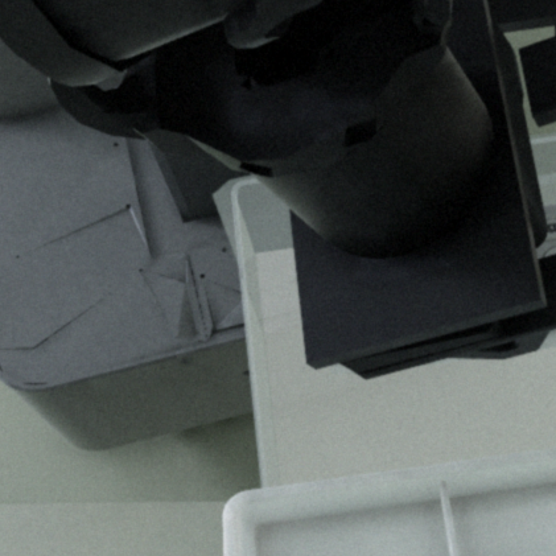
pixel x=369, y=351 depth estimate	0.300m.
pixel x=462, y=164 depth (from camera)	0.284m.
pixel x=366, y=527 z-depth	0.376m.
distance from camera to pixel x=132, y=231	1.039m.
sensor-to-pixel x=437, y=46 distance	0.239m.
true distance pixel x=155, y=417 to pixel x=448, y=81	0.869m.
